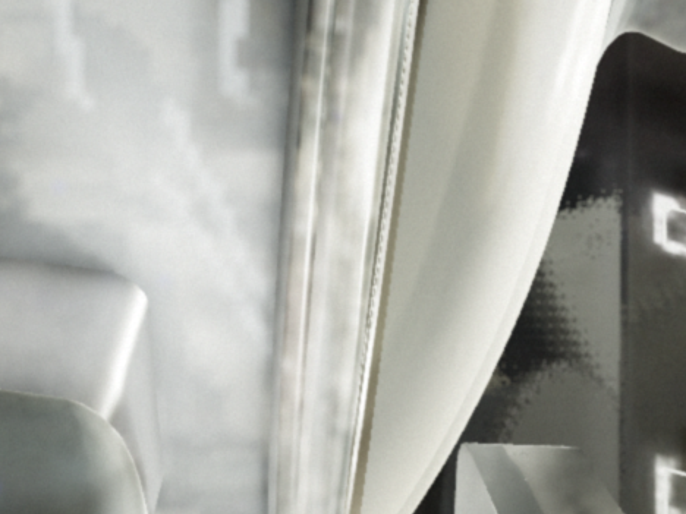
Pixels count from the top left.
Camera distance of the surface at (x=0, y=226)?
Roughly 93 mm.

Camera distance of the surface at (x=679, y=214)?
Roughly 323 mm.

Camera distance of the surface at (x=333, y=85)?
Roughly 81 mm.

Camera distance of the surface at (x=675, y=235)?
Roughly 319 mm.

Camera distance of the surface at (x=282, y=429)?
Roughly 97 mm.

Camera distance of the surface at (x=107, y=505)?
Roughly 74 mm.

